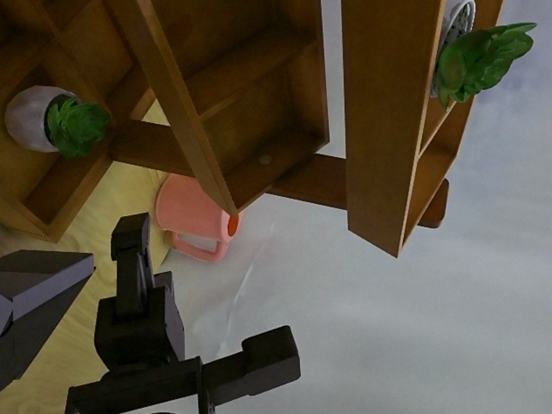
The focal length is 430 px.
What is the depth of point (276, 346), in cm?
34.3
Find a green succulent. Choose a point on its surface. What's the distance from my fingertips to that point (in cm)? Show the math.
Where the fingertips would meet: at (79, 124), depth ~ 15.6 cm
Green succulent: at (77, 125), depth ~ 41.1 cm
Ahead = object depth - fingertip depth = 41.1 - 15.6 = 25.5 cm
Right of the fingertips ~ -13.5 cm
Down from the fingertips ~ -1.4 cm
Total distance = sqrt(ahead**2 + right**2 + down**2) = sqrt(25.5**2 + (-13.5)**2 + (-1.4)**2) = 28.9 cm
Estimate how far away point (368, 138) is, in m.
0.282
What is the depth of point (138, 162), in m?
0.482
